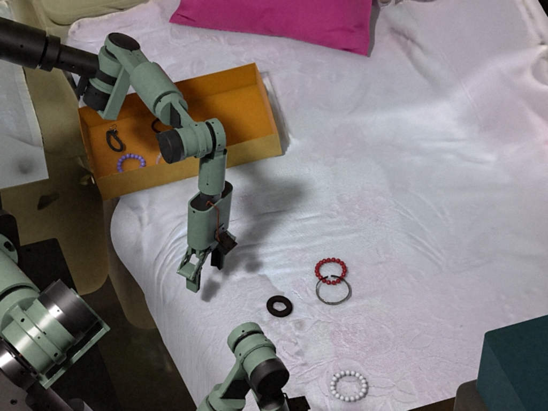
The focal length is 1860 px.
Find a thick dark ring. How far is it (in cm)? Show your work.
Pixel: (270, 304)
Endpoints: (266, 306), (292, 306)
Span in the image = 292 - 266 = 26 px
True span ≈ 4.7 cm
Distance from the camera = focal length × true span / span in the image = 1860 × 4.7 / 26 = 336.2 cm
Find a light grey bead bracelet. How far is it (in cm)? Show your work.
Pixel: (352, 373)
Endpoints: (330, 384), (366, 387)
Span in the image = √((366 - 330)² + (387 - 384)²) = 36 px
True span ≈ 6.4 cm
Distance from the camera = focal length × true span / span in the image = 1860 × 6.4 / 36 = 330.7 cm
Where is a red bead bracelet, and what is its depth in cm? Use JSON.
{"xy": [318, 266], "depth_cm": 344.2}
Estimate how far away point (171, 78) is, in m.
3.806
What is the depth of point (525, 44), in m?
3.773
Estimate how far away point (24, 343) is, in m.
2.667
